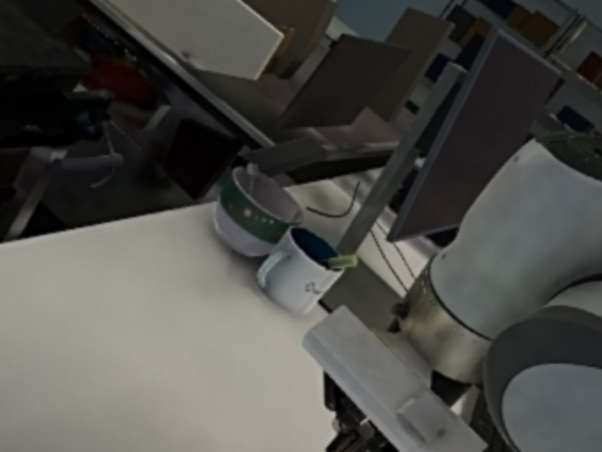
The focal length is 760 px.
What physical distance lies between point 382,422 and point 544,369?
14.1 cm

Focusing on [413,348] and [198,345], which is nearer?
[413,348]

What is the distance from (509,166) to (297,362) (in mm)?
596

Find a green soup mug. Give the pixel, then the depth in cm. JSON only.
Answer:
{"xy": [249, 216], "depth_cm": 113.0}

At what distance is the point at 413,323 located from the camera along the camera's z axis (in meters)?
0.54

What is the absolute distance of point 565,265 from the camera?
465mm

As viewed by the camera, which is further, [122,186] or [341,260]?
[122,186]

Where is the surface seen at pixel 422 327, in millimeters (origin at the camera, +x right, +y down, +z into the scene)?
(84, 71, 530)

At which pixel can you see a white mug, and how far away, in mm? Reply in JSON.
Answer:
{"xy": [297, 292], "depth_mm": 1103}

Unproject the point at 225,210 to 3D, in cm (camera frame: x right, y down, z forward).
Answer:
(-11.6, -2.3, 115.2)

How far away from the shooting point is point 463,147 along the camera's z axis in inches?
42.86

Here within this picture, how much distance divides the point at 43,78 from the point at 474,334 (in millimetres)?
1090

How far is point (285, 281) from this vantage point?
43.37 inches

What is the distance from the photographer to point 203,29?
199.1 centimetres

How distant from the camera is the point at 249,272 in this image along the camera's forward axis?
1.15 meters

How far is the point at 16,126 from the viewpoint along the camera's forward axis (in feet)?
4.03

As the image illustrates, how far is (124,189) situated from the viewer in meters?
2.47

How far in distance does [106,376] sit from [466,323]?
0.41 metres
